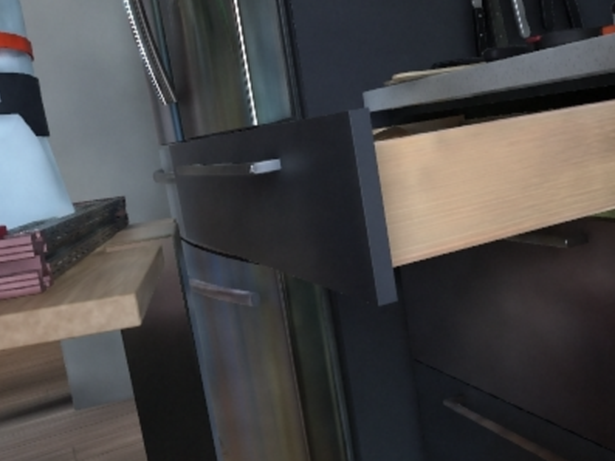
> The fridge door @ (209, 14) closer than the open kitchen drawer @ (315, 177)?
no
> depth from camera for the surface at (575, 183)
(in centimeters) Number only.
64.3
> The surface at (546, 54) is it farther from camera than the surface at (504, 254)?
no
> how much further back is the surface at (107, 157) compared to the surface at (146, 342)
(in centimeters) Number only.
174.0
> how far between the fridge door @ (209, 14) and the open kitchen drawer @ (315, 177)
(in centimeters) Number only.
78.0
> Give me the depth of the surface at (448, 441). (in centimeters) Number only.
127.3
